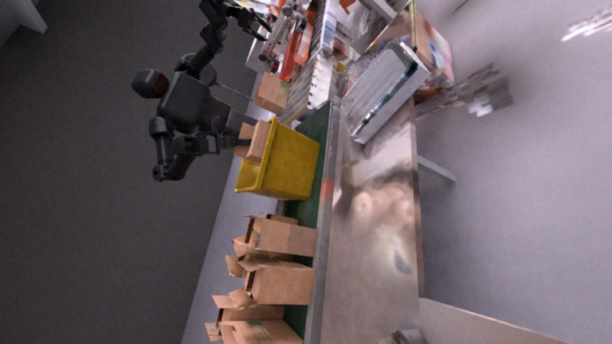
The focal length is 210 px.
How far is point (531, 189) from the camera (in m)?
0.681
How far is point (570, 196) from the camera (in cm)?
60.8
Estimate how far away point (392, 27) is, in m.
1.044
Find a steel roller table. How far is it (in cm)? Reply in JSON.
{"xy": [324, 73], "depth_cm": 113.1}
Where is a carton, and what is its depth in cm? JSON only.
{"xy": [284, 337], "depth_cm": 80.1}
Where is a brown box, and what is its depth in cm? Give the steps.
Pixel: (273, 97)
Edge pixels: (264, 108), (279, 78)
Span in pixels = √((279 - 264)² + (108 - 78)²) = 34 px
Actual span ≈ 20.8 cm
Distance = focal length × actual span / span in pixels = 210 × 20.8 / 34 = 128.5 cm
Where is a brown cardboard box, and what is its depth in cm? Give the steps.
Pixel: (255, 150)
Edge pixels: (247, 159), (258, 121)
Span in pixels = √((258 - 247)² + (159 - 121)²) = 40 px
Actual span ≈ 19.1 cm
Distance = focal length × actual span / span in pixels = 210 × 19.1 / 40 = 100.3 cm
